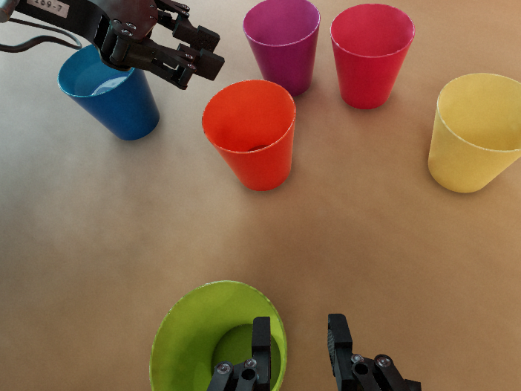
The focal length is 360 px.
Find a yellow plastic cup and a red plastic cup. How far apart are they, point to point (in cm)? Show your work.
Yellow plastic cup: at (461, 160), depth ≈ 27.0 cm
Red plastic cup: at (254, 152), depth ≈ 26.4 cm
Gap across the image ≈ 15.4 cm
Depth gap = 27.0 − 26.4 = 0.6 cm
Straight-line distance = √(gap across the image² + depth gap²) = √(15.4² + 0.6²) = 15.4 cm
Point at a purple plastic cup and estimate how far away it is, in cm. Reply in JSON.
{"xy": [280, 42], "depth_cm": 40.2}
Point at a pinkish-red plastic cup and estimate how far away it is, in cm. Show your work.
Position in the image: (384, 36)
Edge pixels: (343, 100), (383, 4)
Size in the image = √((383 − 343)² + (100 − 4)²) = 104 px
Real size ≈ 9.8 cm
Distance from the camera = focal length × real size / size in the image = 360 × 9.8 / 104 = 33.9 cm
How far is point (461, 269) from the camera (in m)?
0.28
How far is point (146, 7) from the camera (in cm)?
24.9
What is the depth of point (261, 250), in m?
0.31
